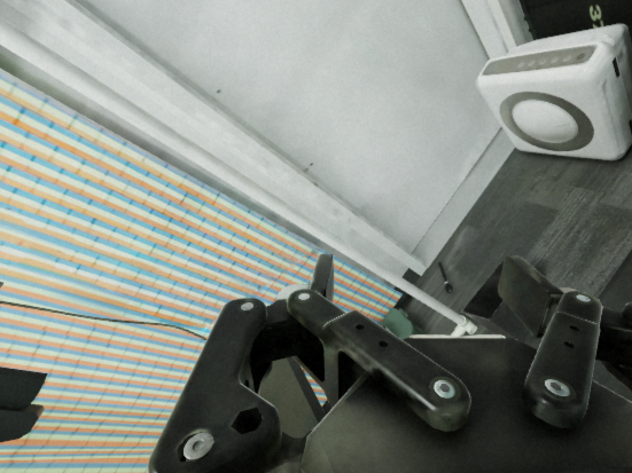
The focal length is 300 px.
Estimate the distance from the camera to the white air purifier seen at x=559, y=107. About 35.8 in.
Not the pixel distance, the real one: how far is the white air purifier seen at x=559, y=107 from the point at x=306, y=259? About 38.2 in.
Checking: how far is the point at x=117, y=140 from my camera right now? About 30.6 in.
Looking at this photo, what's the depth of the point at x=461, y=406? About 2.2 in.
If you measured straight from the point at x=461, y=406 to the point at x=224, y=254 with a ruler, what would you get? About 37.1 in.
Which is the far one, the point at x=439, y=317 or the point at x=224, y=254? The point at x=439, y=317.
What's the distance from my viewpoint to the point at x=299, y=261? About 41.4 in.
